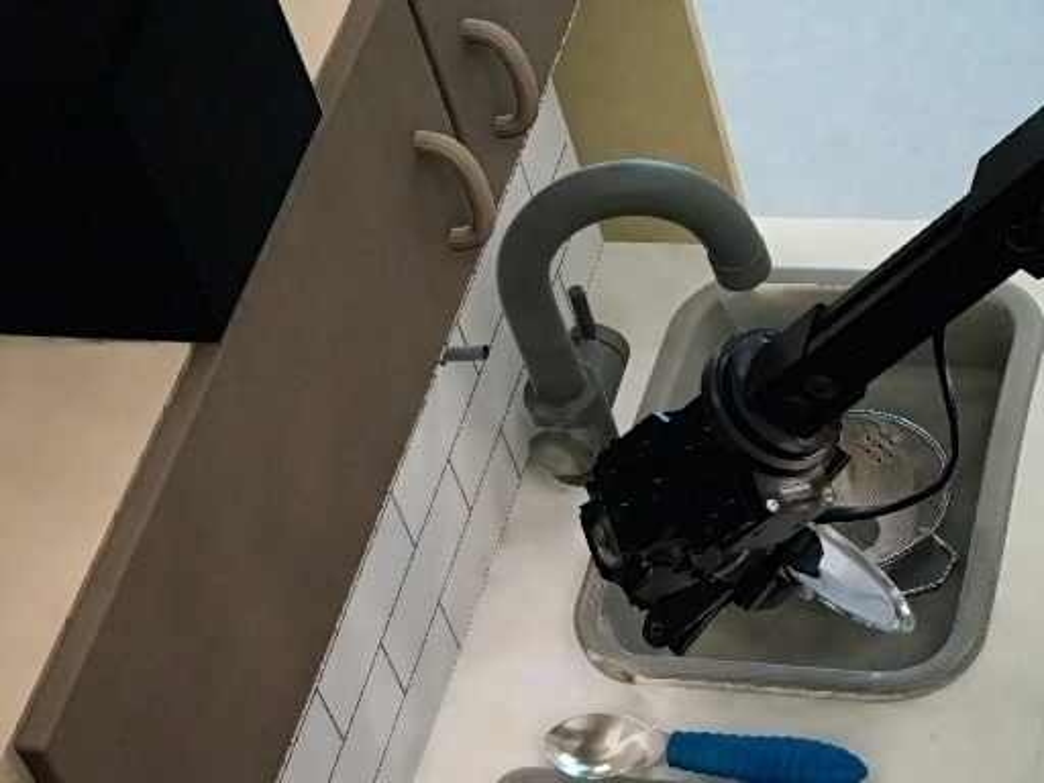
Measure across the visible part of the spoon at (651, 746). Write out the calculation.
Physical span ~ 13.2 cm
Edge pixels: (544, 744), (847, 752)
Span in pixels = sqrt((847 - 544)**2 + (752 - 744)**2) = 303 px
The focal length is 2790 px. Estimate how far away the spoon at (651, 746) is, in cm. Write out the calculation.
Distance = focal length * physical span / span in pixels = 2790 * 13.2 / 303 = 121.5 cm
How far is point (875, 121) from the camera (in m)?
2.408
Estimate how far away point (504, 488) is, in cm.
128.1
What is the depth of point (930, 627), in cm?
126.7
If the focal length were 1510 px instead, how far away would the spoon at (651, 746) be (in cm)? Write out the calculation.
Distance = focal length * physical span / span in pixels = 1510 * 13.2 / 303 = 65.8 cm
